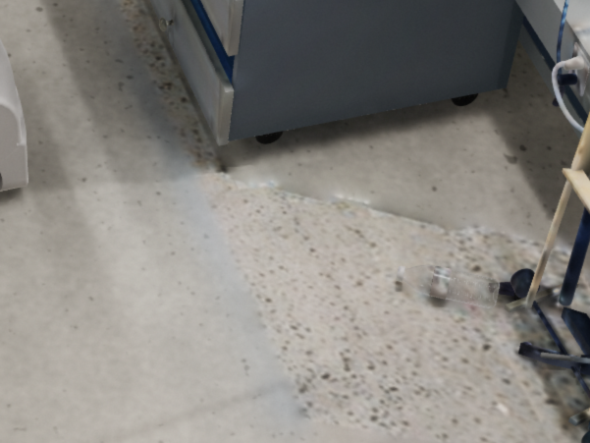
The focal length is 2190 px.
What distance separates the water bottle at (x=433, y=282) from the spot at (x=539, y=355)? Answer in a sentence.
The estimated distance from the spot at (x=539, y=355) to the water bottle at (x=433, y=282) is 24 centimetres.
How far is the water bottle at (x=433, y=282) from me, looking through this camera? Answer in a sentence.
Along the camera's viewing axis, the water bottle at (x=433, y=282) is 413 centimetres out.
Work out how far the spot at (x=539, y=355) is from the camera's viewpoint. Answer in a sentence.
The estimated depth of the spot at (x=539, y=355) from the camera is 408 centimetres.
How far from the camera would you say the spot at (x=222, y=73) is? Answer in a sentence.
The spot at (x=222, y=73) sits 419 centimetres from the camera.
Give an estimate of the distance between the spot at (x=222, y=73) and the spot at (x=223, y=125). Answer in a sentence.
The spot at (x=222, y=73) and the spot at (x=223, y=125) sit about 10 centimetres from each other.
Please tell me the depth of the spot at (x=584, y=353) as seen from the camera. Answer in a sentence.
Along the camera's viewing axis, the spot at (x=584, y=353) is 411 centimetres out.
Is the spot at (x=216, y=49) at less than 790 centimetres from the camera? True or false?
true
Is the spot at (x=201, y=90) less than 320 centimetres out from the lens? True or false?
false
